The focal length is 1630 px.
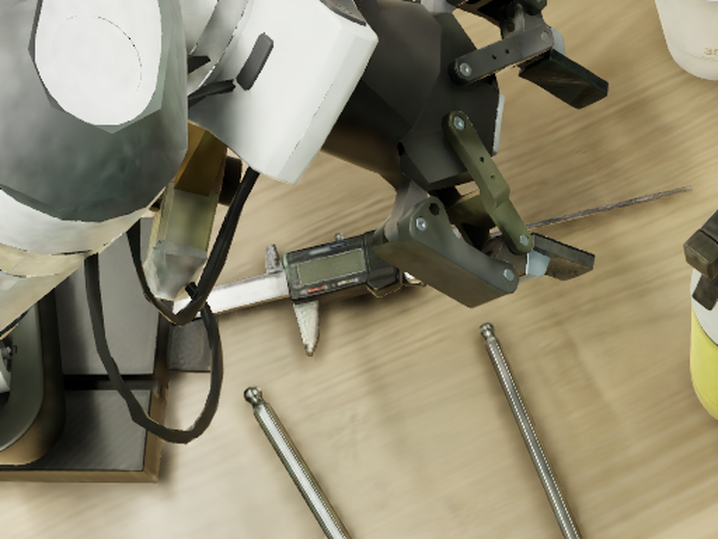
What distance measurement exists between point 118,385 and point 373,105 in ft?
0.510

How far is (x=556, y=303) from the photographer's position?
87.3cm

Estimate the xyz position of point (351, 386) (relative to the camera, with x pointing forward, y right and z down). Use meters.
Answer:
(0.878, -0.004, 0.063)

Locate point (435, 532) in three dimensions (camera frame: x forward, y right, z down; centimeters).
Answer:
(83.8, 3.9, 13.5)

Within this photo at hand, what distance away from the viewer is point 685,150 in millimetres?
894

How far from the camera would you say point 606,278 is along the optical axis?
0.873 meters

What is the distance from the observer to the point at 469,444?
2.797 ft

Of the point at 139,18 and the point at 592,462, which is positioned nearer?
the point at 139,18

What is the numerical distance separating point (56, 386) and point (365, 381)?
0.538 ft

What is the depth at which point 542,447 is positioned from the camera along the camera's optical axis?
0.834m

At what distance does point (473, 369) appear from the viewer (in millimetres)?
868

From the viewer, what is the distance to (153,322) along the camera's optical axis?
34.86 inches

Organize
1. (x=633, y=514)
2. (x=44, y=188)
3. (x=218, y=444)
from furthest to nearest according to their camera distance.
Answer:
(x=218, y=444) → (x=633, y=514) → (x=44, y=188)

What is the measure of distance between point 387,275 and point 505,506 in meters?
0.139

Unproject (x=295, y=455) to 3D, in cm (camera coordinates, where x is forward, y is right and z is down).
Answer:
(85.6, -3.4, 9.8)

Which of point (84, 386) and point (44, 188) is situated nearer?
point (44, 188)

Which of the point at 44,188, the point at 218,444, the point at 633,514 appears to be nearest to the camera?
the point at 44,188

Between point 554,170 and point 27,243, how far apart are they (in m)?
0.429

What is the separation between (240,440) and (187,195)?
22.6 centimetres

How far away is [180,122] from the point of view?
21.73 inches

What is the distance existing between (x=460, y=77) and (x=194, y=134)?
4.54 inches

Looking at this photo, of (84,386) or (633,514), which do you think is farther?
(84,386)

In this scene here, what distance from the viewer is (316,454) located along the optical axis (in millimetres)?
867
